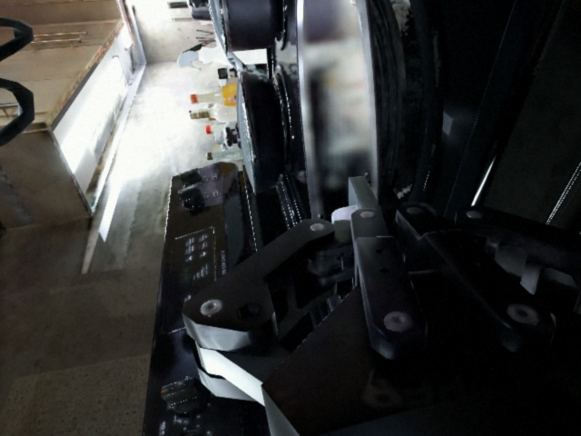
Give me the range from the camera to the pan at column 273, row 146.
Roughly 68.3cm
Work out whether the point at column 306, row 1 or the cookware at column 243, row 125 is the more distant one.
The cookware at column 243, row 125
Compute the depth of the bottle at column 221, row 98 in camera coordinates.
Roughly 99.3cm
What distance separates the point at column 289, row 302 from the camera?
Roughly 11.2cm
